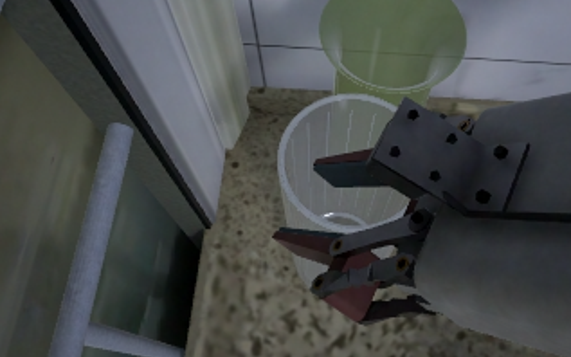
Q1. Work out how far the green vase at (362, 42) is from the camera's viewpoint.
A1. About 40.4 centimeters.

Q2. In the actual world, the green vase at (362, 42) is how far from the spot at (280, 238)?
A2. About 20.1 centimeters.

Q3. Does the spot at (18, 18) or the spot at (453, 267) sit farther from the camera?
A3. The spot at (18, 18).

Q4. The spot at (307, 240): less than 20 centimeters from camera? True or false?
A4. False.

